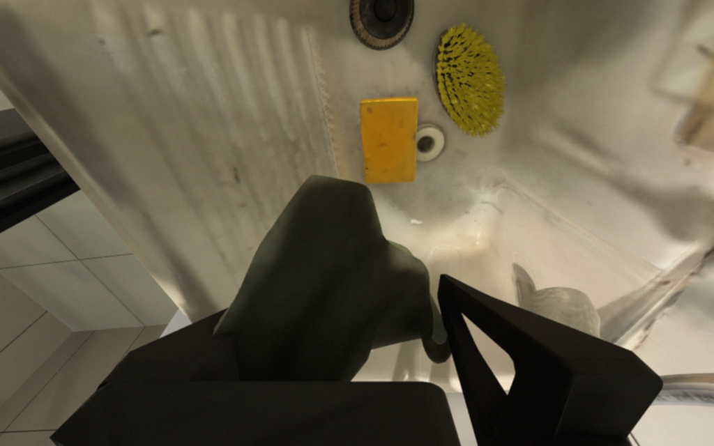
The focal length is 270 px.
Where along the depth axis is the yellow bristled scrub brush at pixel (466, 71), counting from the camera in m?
0.304
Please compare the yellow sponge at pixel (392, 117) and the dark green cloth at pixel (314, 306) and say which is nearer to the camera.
dark green cloth
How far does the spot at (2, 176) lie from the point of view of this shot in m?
0.337
